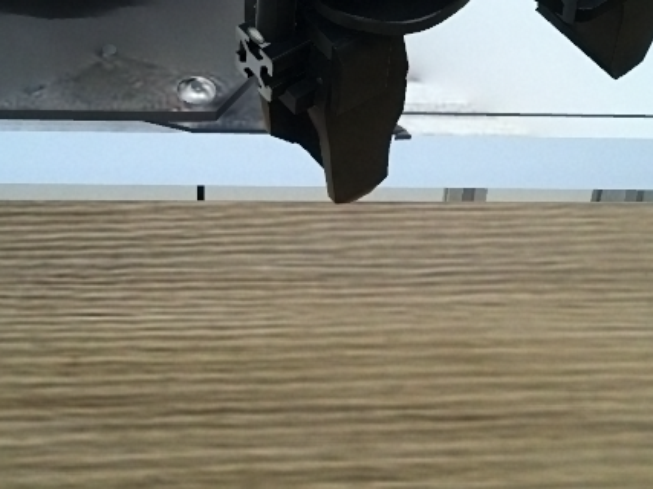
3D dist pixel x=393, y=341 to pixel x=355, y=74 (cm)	19.0
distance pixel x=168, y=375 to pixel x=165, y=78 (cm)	10.5
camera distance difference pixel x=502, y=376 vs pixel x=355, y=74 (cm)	17.8
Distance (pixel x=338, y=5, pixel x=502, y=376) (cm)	20.1
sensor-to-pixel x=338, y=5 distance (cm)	41.2
